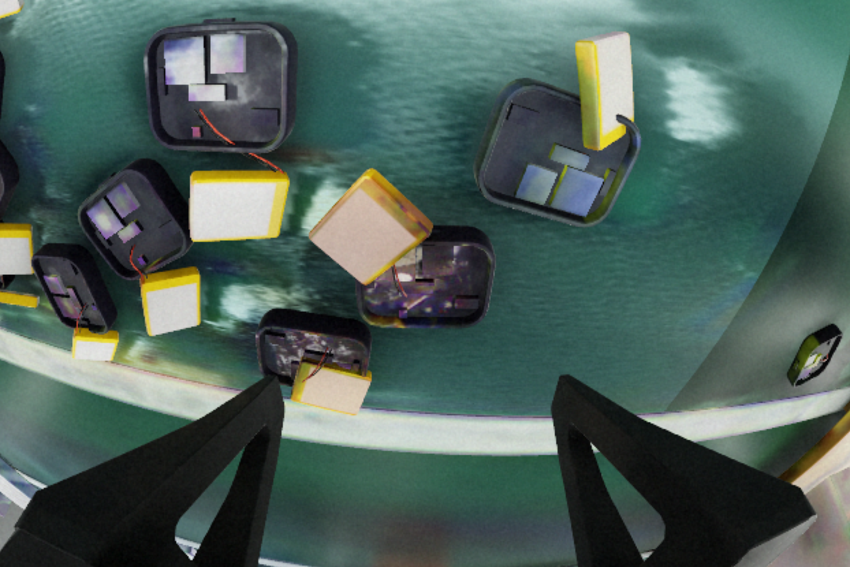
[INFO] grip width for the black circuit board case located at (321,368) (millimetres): 50
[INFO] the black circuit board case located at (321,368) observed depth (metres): 0.177
